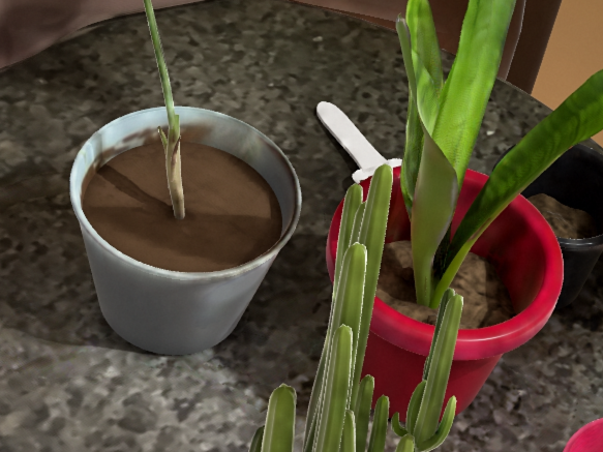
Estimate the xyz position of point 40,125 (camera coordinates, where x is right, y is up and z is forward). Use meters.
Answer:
(-0.184, 0.071, 1.321)

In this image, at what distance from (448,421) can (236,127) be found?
504 millimetres

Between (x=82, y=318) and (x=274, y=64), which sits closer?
(x=82, y=318)

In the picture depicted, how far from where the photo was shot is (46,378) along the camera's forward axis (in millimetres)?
1176

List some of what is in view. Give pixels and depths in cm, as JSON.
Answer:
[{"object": "green snake plant", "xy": [438, 132], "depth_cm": 109.2}, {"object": "sprout", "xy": [173, 128], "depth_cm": 112.0}]

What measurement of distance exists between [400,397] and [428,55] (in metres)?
0.220

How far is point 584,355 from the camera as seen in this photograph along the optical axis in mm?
1252

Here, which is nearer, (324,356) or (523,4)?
(324,356)

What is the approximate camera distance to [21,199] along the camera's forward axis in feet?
4.175

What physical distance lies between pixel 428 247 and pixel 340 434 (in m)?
0.422

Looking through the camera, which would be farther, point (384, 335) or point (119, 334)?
point (119, 334)

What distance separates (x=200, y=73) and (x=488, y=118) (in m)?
0.217

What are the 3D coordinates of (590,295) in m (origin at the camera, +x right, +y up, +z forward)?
(0.199, -0.048, 1.289)

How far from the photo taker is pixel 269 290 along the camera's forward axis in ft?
4.103

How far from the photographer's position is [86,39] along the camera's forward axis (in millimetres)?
1386

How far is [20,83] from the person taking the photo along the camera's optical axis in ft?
4.416

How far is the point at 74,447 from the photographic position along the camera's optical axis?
1.145 m

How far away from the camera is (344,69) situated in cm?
140.4
